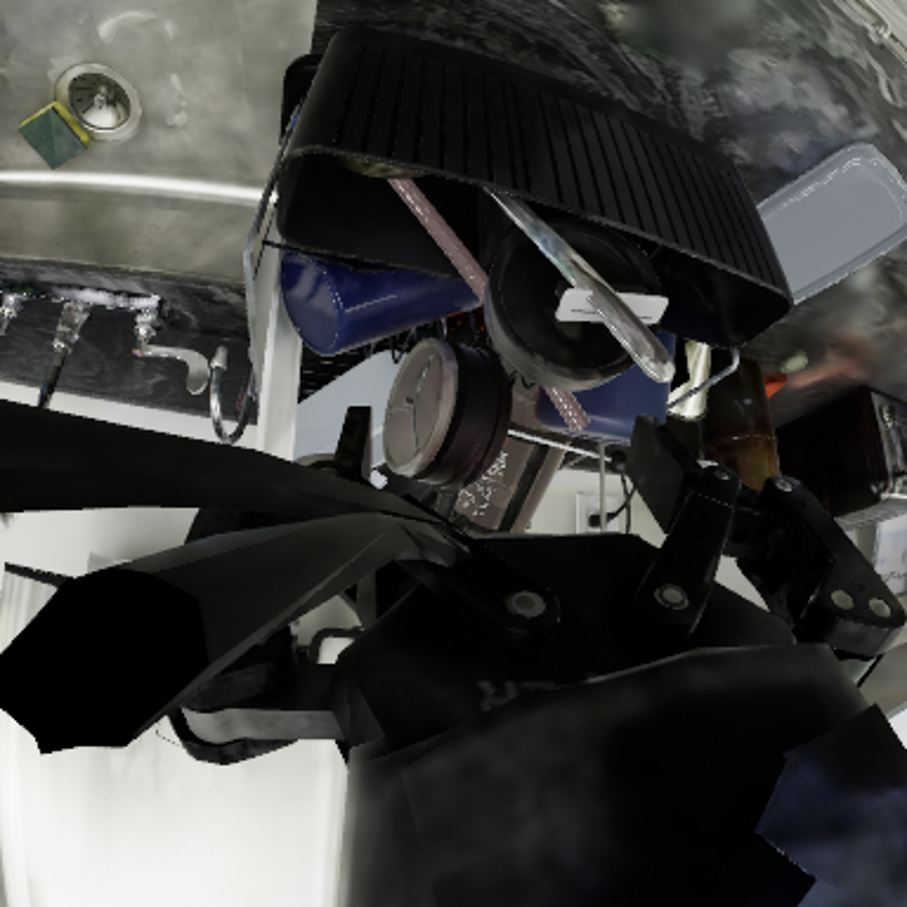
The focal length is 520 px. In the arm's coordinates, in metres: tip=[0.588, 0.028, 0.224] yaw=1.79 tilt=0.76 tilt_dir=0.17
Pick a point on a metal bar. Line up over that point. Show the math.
Metal bar: at (657, 369)
Where the gripper would land: (488, 101)
Gap right in the image: about 0.056 m
Gap up in the image: about 0.010 m, after correcting for the viewing angle (in raw pixels, the point is below the landing spot)
Image right, in the arm's axes = (cos(yaw), sin(yaw)) = (cos(1.79), sin(1.79)) = (-0.217, 0.976)
Image up, in the arm's axes = (-sin(yaw), cos(yaw)) = (-0.976, -0.217)
Move = gap right * image right + gap up * image up = 0.056 * (-0.217, 0.976) + 0.010 * (-0.976, -0.217) = (-0.022, 0.052) m
Goal = tip + move = (0.588, 0.028) + (-0.022, 0.052) = (0.566, 0.080) m
Distance to move = sqrt((-0.022)^2 + 0.052^2) = 0.056 m
Lined up to begin with (within 0.02 m)? 0.056 >= 0.02, so no
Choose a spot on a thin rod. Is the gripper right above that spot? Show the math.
Thin rod: at (475, 279)
Where the gripper would land: (488, 101)
Gap right in the image: about -0.006 m
Gap up in the image: about -0.027 m
Image right, in the arm's axes = (cos(yaw), sin(yaw)) = (cos(1.79), sin(1.79)) = (-0.217, 0.976)
Image up, in the arm's axes = (-sin(yaw), cos(yaw)) = (-0.976, -0.217)
Move = gap right * image right + gap up * image up = -0.006 * (-0.217, 0.976) + (-0.027) * (-0.976, -0.217) = (0.028, 0.000) m
Goal = tip + move = (0.588, 0.028) + (0.028, 0.000) = (0.616, 0.028) m
Distance to move = sqrt(0.028^2 + 0.000^2) = 0.028 m
Lined up (within 0.02 m)? 0.028 >= 0.02, so no
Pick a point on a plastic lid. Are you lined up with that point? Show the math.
Plastic lid: at (832, 246)
Where the gripper would land: (488, 101)
Gap right in the image: about 0.356 m
Gap up in the image: about -0.106 m
Image right, in the arm's axes = (cos(yaw), sin(yaw)) = (cos(1.79), sin(1.79)) = (-0.217, 0.976)
Image up, in the arm's axes = (-sin(yaw), cos(yaw)) = (-0.976, -0.217)
Move = gap right * image right + gap up * image up = 0.356 * (-0.217, 0.976) + (-0.106) * (-0.976, -0.217) = (0.026, 0.370) m
Goal = tip + move = (0.588, 0.028) + (0.026, 0.370) = (0.614, 0.398) m
Distance to move = sqrt(0.026^2 + 0.370^2) = 0.371 m
Lined up (within 0.02 m)? 0.371 >= 0.02, so no
